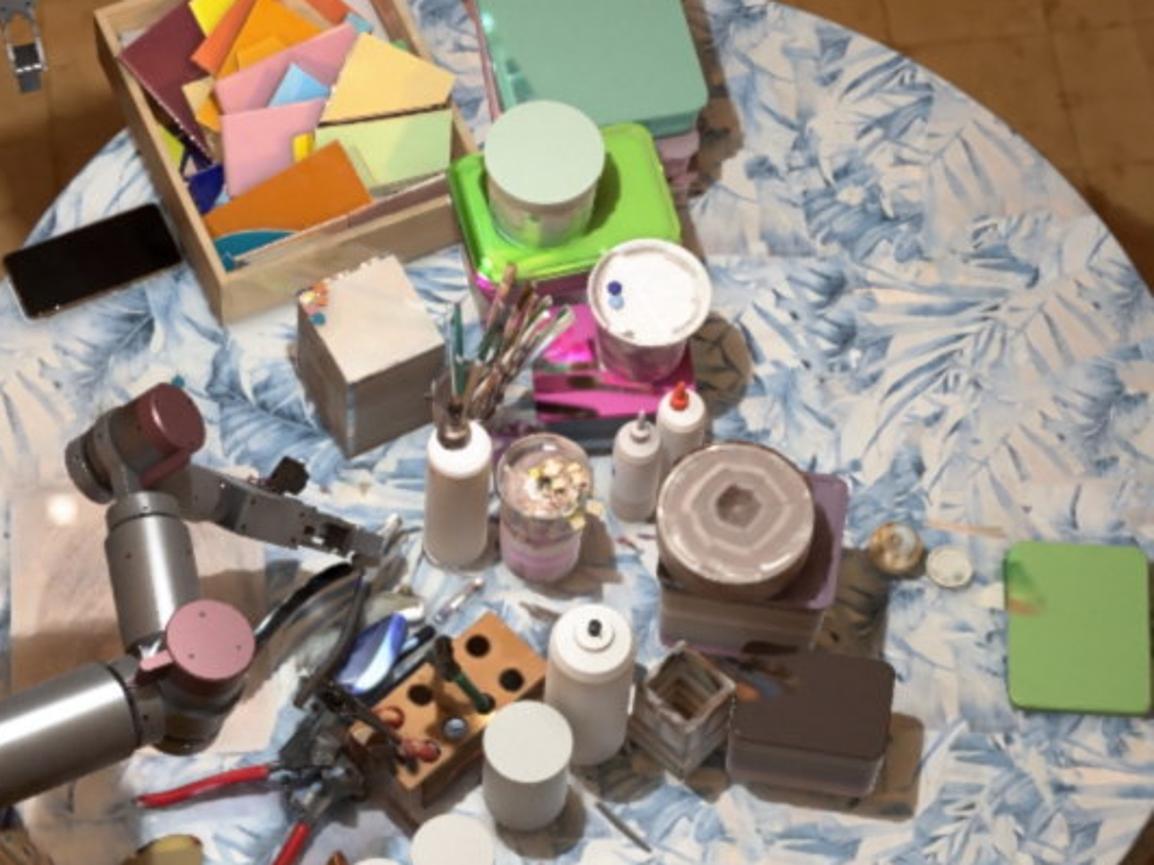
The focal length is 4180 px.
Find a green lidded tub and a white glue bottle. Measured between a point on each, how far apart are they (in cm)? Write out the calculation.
Green lidded tub: pixel (553, 198), depth ≈ 375.8 cm
White glue bottle: pixel (466, 470), depth ≈ 371.9 cm
Gap across the image ≈ 25.6 cm
Depth gap = 375.8 - 371.9 = 3.9 cm
Total distance = √(gap across the image² + depth gap²) = √(25.6² + 3.9²) = 25.9 cm
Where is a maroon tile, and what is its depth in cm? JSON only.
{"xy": [168, 51], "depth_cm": 404.3}
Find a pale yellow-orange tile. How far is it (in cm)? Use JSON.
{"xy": [370, 90], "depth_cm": 396.9}
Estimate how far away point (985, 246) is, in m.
4.059
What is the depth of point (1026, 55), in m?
5.072
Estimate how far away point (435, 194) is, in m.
3.968
